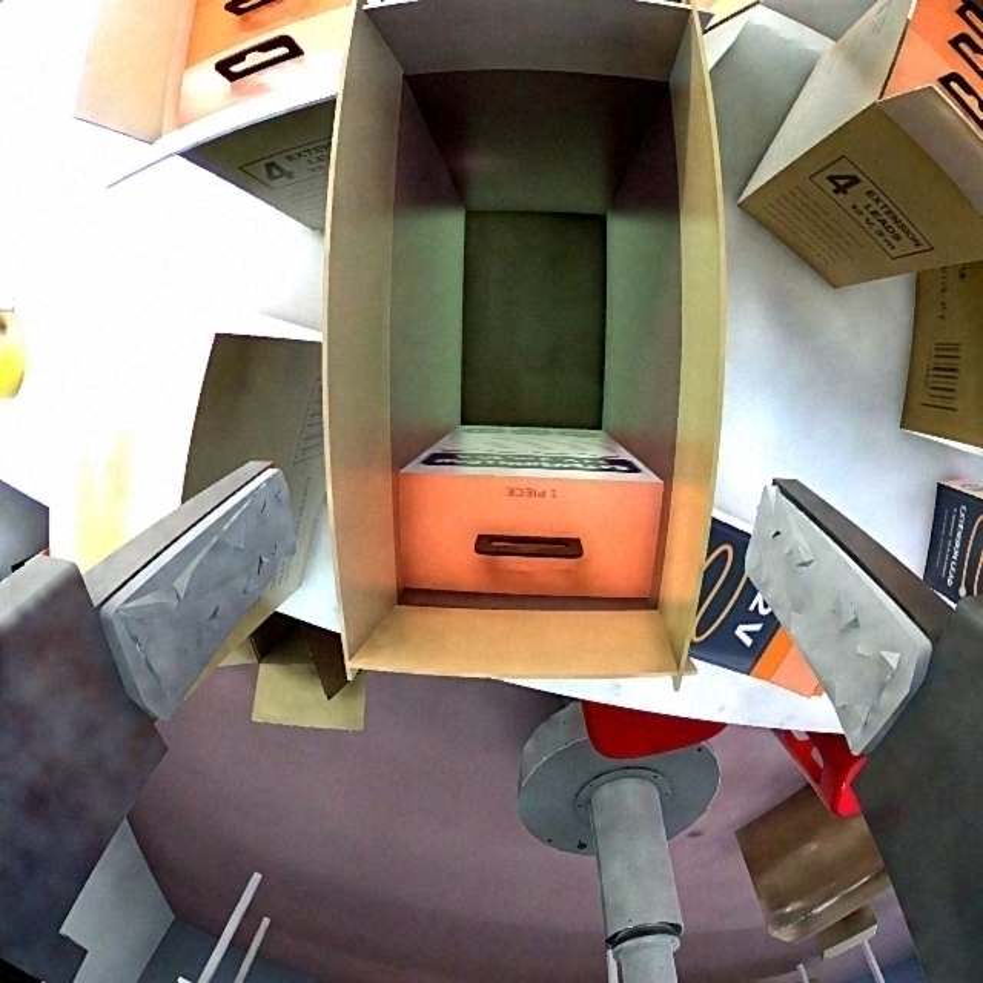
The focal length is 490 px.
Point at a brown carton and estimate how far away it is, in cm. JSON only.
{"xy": [825, 192], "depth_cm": 22.1}
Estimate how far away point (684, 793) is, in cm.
104.3
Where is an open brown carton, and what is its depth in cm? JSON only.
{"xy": [518, 177], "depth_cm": 26.3}
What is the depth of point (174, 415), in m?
0.187
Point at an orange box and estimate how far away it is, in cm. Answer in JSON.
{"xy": [484, 506], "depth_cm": 19.9}
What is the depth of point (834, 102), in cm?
18.0
